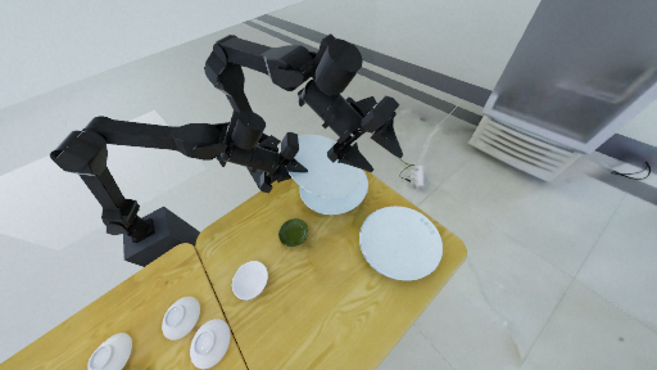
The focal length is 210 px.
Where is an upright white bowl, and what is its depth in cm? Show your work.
Position in the image: (244, 288)
Edge pixels: (238, 269), (261, 291)
Size in pixels = √((261 − 238)² + (291 − 269)²) = 32 px
Physical size ≈ 8.7 cm
Distance = focal length × physical size ÷ size in pixels = 210 × 8.7 ÷ 32 = 57.1 cm
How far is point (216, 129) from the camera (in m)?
0.470
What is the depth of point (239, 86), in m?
0.559
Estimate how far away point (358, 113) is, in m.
0.406
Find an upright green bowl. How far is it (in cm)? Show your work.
Position in the image: (298, 234)
Edge pixels: (282, 243), (304, 222)
Size in pixels = √((304 − 282)² + (243 − 222)²) = 30 px
Physical size ≈ 8.8 cm
Distance = focal length × physical size ÷ size in pixels = 210 × 8.8 ÷ 30 = 61.6 cm
